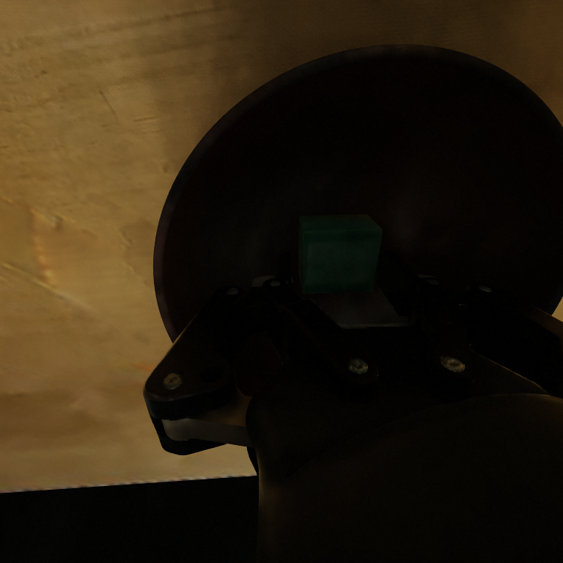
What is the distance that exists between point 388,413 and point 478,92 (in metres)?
0.100

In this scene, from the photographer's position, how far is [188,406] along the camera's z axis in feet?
0.233

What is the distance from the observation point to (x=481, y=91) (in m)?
0.084

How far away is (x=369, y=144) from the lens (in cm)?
13.0

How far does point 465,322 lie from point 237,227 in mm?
119

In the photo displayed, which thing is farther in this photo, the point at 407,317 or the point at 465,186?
the point at 407,317

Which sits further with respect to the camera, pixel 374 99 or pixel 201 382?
pixel 374 99

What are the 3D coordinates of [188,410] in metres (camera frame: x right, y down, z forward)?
(-0.025, 0.034, 0.072)

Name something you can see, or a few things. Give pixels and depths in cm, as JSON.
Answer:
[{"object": "green block", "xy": [348, 268], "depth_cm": 14.3}]

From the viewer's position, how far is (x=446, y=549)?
1.08 inches

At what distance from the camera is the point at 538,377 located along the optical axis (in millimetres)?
87

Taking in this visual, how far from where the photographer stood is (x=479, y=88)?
0.083m

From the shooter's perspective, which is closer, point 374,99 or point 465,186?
point 374,99

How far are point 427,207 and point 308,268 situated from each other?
7.4 centimetres

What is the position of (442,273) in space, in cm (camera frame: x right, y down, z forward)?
(9.5, -0.5, 16.0)

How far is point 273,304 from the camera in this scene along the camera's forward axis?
0.108 m

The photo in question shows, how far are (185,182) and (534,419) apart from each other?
9.9 cm

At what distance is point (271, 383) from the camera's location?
2.99 inches
